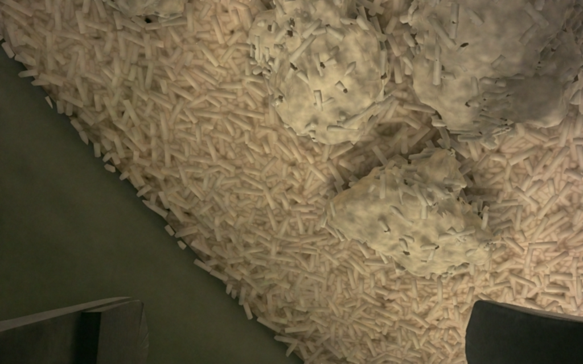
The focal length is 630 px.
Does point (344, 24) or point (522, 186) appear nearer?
point (344, 24)

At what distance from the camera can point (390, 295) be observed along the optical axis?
0.607ft

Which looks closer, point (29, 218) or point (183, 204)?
point (29, 218)

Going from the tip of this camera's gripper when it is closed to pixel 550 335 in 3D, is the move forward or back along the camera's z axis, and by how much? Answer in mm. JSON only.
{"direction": "back", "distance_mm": 31}

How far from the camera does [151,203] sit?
0.18m

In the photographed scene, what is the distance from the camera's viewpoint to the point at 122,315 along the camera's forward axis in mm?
104

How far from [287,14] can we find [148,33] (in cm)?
4.2

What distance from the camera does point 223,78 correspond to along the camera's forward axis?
0.16 meters

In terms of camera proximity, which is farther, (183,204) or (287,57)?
(183,204)

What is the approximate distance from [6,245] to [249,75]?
0.07 metres

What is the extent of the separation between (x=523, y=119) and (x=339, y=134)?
3.9 centimetres

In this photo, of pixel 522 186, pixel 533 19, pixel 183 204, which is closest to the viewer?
pixel 533 19

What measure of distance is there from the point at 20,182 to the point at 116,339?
2.97 inches

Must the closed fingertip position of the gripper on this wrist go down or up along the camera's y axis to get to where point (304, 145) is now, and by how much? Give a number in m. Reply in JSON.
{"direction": "up", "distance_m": 0.030}

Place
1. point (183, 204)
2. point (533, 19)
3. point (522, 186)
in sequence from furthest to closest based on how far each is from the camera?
point (183, 204) > point (522, 186) > point (533, 19)

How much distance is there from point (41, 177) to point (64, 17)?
0.04 m

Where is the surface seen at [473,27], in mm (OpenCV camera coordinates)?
(34, -29, 118)

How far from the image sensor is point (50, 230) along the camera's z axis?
6.35 inches

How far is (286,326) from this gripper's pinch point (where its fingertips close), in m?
0.09

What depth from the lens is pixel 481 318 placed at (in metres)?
0.12

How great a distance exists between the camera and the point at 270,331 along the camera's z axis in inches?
7.94

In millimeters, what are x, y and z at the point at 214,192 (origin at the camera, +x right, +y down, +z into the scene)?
(-22, 3, 176)

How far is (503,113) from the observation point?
0.439 feet

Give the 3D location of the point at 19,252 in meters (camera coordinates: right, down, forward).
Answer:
(-0.067, 0.017, 0.154)

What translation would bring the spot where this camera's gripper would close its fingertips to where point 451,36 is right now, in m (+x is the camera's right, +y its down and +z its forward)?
(0.026, -0.048, 0.001)

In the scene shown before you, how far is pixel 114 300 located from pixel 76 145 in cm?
7.7

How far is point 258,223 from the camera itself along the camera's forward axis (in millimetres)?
180
